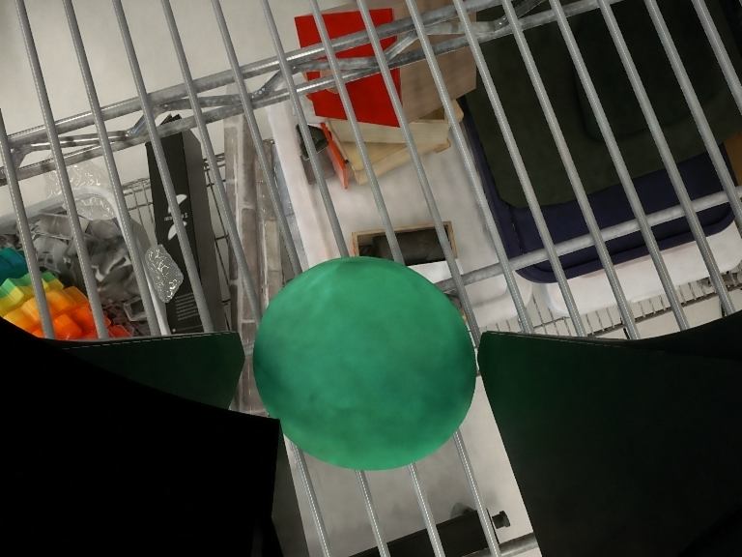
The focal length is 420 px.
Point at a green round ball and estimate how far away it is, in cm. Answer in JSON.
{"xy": [335, 378], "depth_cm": 10.3}
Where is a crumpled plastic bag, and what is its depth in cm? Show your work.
Pixel: (164, 262)
Endpoints: (151, 246), (174, 293)
Span in the image = sqrt((174 - 151)^2 + (293 - 246)^2) = 52 px
True span: about 8.0 cm
Distance from the camera = focal length * true span / span in the image = 420 * 8.0 / 52 = 64.6 cm
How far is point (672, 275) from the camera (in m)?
0.586
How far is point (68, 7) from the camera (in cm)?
17.7
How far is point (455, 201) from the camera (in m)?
0.605
